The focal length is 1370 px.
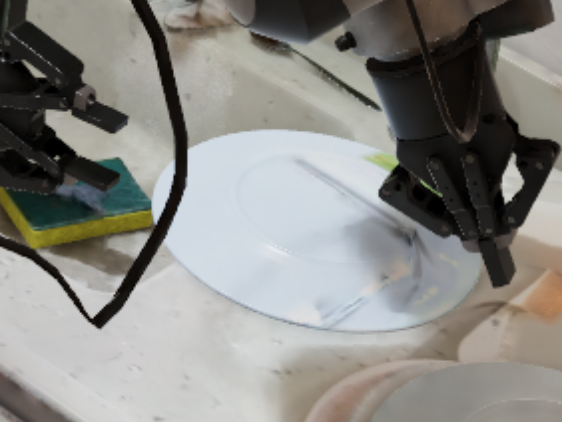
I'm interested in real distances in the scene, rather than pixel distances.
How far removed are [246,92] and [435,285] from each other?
307 millimetres

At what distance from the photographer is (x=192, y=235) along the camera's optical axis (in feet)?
3.223

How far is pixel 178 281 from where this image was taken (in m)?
0.947

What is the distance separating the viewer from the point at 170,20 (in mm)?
1234

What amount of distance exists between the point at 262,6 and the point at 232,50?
20.16 inches

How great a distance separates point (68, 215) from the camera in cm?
112.0

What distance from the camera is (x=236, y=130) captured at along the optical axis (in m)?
1.212

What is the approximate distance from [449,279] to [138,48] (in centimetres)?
41.2

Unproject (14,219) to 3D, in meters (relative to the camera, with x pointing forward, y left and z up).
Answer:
(1.133, 0.219, -0.008)

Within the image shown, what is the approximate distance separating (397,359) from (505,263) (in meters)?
0.099

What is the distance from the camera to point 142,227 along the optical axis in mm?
1164

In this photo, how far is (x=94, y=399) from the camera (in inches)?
31.48

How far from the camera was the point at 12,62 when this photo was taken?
1.045 m

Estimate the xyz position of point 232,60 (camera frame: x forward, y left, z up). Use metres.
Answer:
(1.215, 0.043, 0.132)

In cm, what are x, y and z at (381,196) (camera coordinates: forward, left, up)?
(93.0, -6.8, 1.0)

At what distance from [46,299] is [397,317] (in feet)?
0.789

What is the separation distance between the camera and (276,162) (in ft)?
3.486
